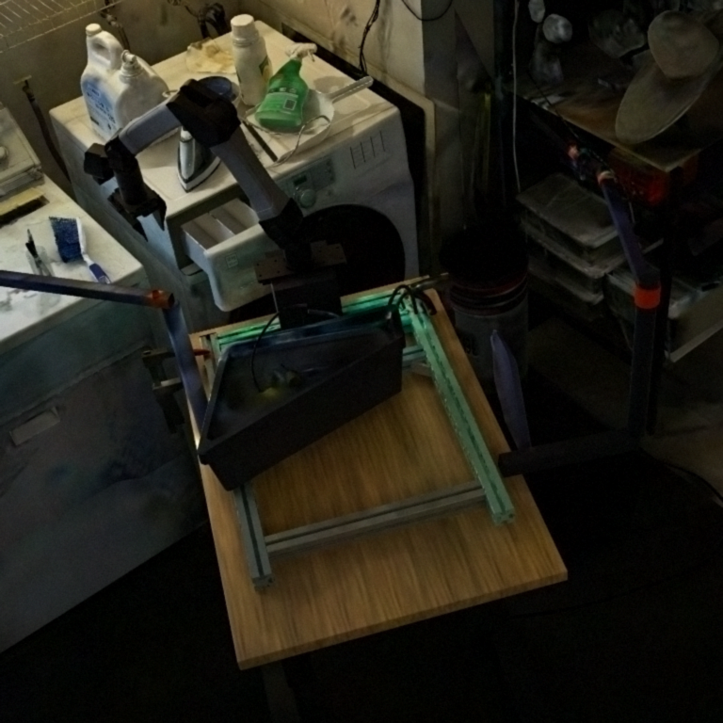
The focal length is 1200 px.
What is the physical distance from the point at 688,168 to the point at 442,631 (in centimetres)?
133.6

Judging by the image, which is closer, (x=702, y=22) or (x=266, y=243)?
(x=266, y=243)

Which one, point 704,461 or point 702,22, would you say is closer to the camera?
point 702,22

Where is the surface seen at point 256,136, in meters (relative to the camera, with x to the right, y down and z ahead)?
(-0.264, -0.565, 3.021)

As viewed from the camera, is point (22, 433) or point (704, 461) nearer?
point (22, 433)

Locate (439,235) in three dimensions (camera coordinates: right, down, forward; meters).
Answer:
(0.221, -0.358, 3.418)

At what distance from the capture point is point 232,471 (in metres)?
2.313

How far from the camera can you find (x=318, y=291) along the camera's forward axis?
261.1 centimetres

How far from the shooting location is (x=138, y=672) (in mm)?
3126

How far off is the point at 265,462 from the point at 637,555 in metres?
1.317

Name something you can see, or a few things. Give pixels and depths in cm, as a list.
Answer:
- green spray bottle (287,110): 300.0 cm
- yellow rectangular block (8,203): 304.3 cm
- stained cream sheet (214,62): 330.7 cm
- tote (352,371): 237.0 cm

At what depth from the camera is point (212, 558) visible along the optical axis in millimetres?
3371

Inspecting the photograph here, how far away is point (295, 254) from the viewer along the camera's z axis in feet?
8.473

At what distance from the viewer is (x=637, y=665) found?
9.823 ft

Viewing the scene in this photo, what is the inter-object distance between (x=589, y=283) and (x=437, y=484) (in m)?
1.283

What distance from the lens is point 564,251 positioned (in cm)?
346.7

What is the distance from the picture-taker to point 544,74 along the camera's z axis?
3.178 m

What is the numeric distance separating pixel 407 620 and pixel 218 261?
97.4 cm
